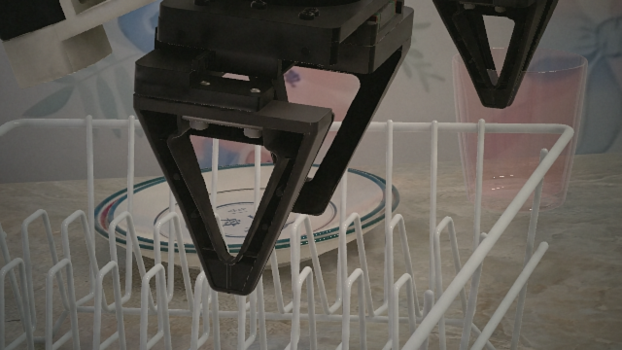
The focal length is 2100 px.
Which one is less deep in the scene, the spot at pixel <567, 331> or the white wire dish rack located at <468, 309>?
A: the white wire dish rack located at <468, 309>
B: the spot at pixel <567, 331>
A: the white wire dish rack located at <468, 309>

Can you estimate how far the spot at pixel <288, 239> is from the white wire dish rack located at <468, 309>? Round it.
1 foot

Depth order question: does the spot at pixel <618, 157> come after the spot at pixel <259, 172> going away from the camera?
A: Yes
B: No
A: Yes

